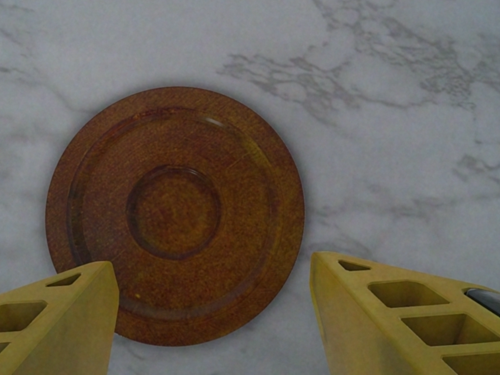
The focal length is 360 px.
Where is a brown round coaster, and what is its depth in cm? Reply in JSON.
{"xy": [172, 195], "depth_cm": 15.7}
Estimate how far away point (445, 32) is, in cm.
17.1
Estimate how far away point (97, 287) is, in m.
0.081
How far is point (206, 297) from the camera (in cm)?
15.2
